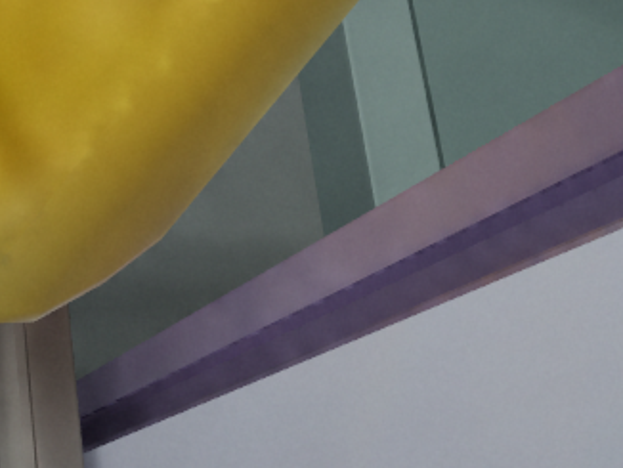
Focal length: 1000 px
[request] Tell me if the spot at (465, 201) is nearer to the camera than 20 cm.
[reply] Yep
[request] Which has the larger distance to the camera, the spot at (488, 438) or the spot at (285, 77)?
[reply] the spot at (285, 77)
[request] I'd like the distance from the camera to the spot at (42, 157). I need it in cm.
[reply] 13.3 cm, roughly.
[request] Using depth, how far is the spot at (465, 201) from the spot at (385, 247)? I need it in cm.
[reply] 2.1 cm
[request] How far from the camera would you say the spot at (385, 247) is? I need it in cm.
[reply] Close to 16.5 cm.
